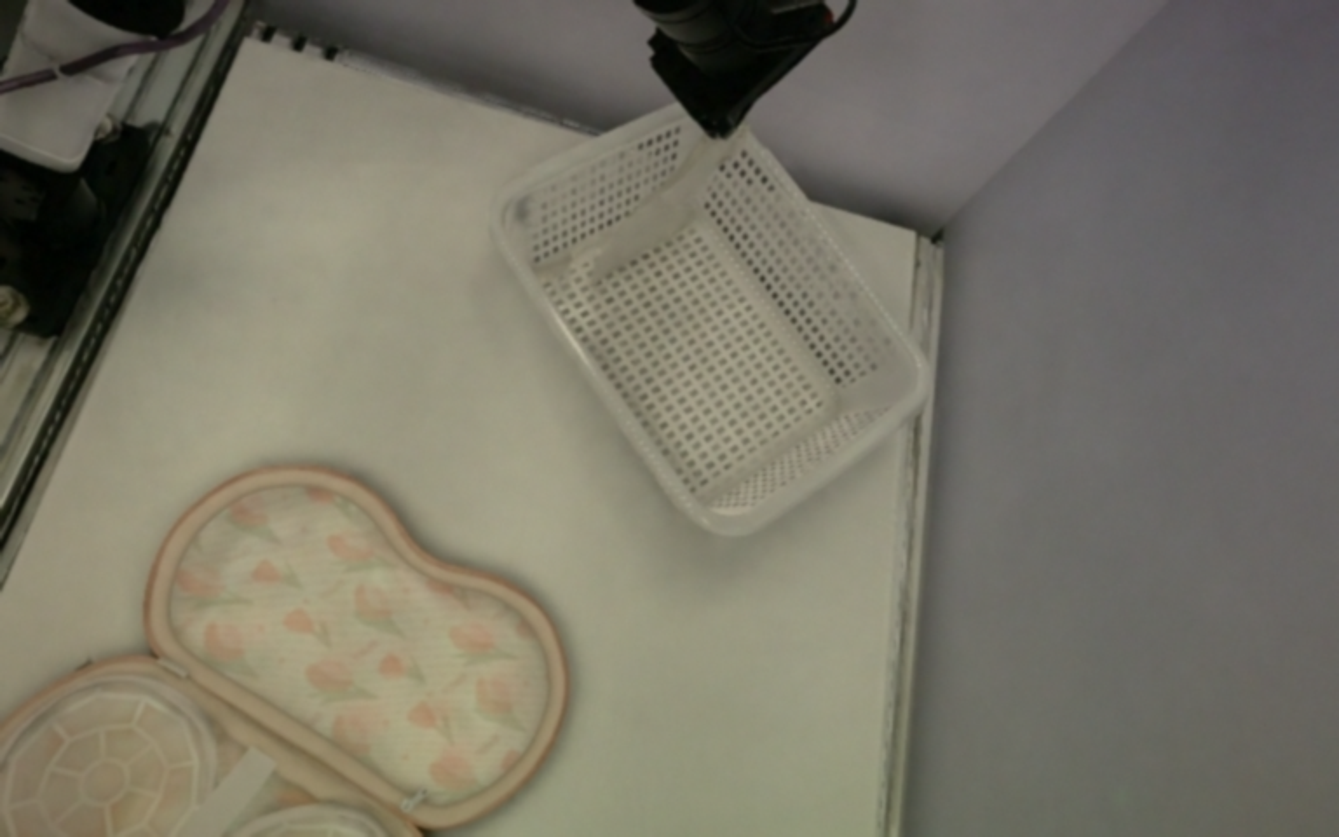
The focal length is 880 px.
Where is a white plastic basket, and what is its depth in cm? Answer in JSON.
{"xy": [509, 213], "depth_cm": 73.1}
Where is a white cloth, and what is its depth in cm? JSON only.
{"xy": [645, 224], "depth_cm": 74.0}
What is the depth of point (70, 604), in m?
0.645
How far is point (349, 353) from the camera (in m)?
0.757
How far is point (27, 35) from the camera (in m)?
0.490
